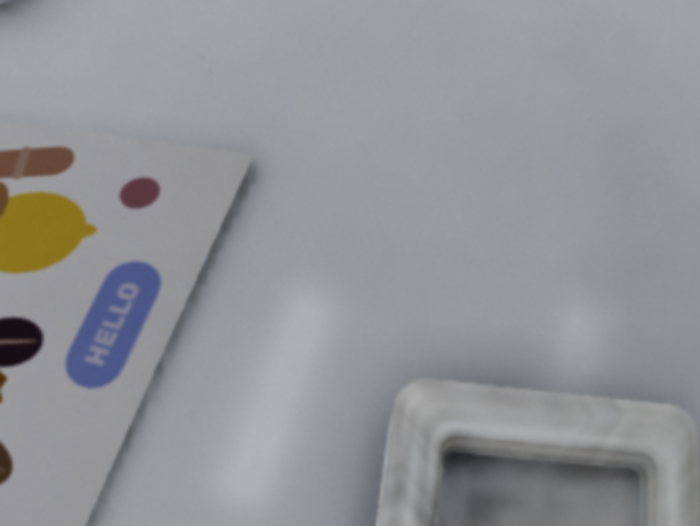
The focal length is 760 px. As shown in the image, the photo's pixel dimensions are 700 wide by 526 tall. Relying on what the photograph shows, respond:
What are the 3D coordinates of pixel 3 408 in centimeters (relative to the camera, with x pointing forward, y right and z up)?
(19.1, -9.5, -4.0)

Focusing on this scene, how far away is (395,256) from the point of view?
0.220 m

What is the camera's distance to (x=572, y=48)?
26.7cm

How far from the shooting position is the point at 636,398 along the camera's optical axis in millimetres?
199

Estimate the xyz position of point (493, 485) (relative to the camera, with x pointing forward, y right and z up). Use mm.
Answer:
(171, 34, -52)

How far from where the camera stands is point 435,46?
26.5 centimetres

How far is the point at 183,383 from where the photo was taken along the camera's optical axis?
19.9cm

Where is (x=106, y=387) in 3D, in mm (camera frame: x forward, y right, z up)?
(195, -65, -34)

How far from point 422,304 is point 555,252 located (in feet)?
0.148

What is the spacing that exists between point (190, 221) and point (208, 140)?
3.4 centimetres

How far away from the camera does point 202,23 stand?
10.63 inches

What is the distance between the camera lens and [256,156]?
23.8cm

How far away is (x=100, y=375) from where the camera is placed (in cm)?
19.7

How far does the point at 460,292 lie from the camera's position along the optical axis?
21.5cm

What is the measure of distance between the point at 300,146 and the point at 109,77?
0.077 metres

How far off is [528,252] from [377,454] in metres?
0.076

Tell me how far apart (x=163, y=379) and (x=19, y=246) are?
0.065m
